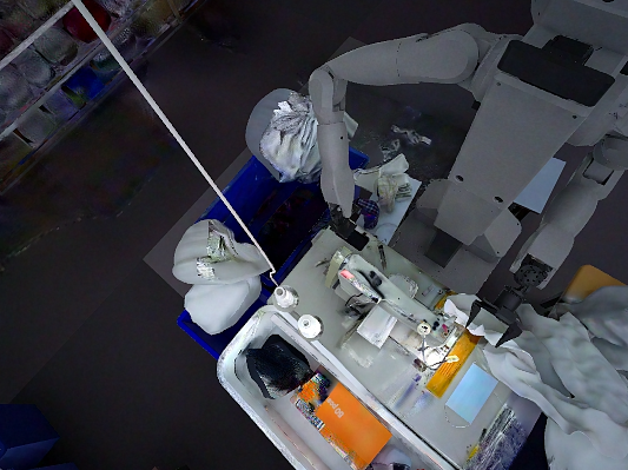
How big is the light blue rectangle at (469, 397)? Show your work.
Actual size: about 17.3 cm
Edge pixels: (458, 414), (486, 372)
Apparent size = sqrt((486 - 458)^2 + (414 - 372)^2) = 50 px
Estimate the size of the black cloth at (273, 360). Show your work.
Actual size: about 22.2 cm
Edge pixels: (263, 344), (293, 390)
Apparent size = sqrt((293 - 263)^2 + (390 - 344)^2) = 55 px
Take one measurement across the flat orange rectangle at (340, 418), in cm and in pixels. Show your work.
Actual size: about 18.1 cm
Edge pixels: (322, 436), (359, 400)
Apparent size = sqrt((359 - 322)^2 + (436 - 400)^2) = 52 px
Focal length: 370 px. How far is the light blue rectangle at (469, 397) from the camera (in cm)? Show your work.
Depth = focal length * actual size / apparent size = 370 * 17.3 / 50 = 128.0 cm
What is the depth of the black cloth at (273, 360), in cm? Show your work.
Depth = focal length * actual size / apparent size = 370 * 22.2 / 55 = 149.3 cm
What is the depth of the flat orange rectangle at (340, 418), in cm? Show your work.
Depth = focal length * actual size / apparent size = 370 * 18.1 / 52 = 128.8 cm
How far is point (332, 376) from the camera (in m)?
1.384
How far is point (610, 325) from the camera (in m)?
1.334
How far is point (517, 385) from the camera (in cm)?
117.8
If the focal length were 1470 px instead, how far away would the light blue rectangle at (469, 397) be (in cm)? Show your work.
Depth = focal length * actual size / apparent size = 1470 * 17.3 / 50 = 508.6 cm
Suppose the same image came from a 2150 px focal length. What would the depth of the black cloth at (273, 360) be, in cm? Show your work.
Depth = focal length * actual size / apparent size = 2150 * 22.2 / 55 = 867.8 cm
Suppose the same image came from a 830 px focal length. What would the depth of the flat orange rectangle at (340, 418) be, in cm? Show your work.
Depth = focal length * actual size / apparent size = 830 * 18.1 / 52 = 288.9 cm
